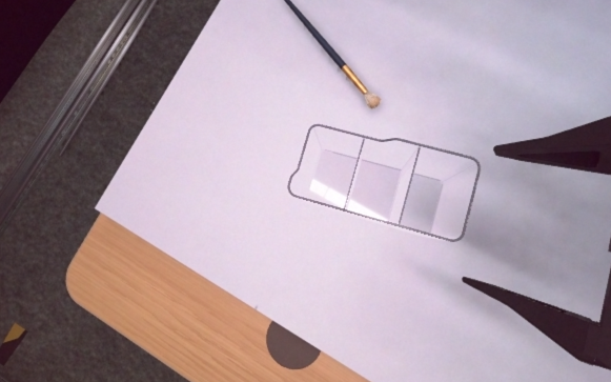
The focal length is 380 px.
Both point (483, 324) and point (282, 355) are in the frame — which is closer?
point (483, 324)

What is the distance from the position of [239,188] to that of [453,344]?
0.25m

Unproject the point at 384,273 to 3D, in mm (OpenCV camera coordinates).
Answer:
(74, 77, 356)

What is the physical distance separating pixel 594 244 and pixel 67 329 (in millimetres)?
1212

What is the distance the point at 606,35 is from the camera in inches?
13.97

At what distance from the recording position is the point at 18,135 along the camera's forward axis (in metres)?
1.14

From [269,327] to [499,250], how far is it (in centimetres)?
23.2

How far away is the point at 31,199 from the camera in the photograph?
111.5 centimetres

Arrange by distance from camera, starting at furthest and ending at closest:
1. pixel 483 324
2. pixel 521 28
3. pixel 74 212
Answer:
pixel 74 212, pixel 521 28, pixel 483 324

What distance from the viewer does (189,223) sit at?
0.38m

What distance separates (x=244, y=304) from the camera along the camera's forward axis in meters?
0.39

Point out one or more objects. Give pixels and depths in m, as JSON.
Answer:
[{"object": "makeup brush", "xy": [372, 100], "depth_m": 0.362}]

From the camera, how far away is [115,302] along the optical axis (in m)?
0.41

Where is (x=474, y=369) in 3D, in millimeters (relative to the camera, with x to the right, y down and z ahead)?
(151, 159, 338)

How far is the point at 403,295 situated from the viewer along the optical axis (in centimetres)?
35.2

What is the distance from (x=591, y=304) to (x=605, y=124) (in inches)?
7.99

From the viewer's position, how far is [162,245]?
38.4 centimetres

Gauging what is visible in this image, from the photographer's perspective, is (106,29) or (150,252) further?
(106,29)
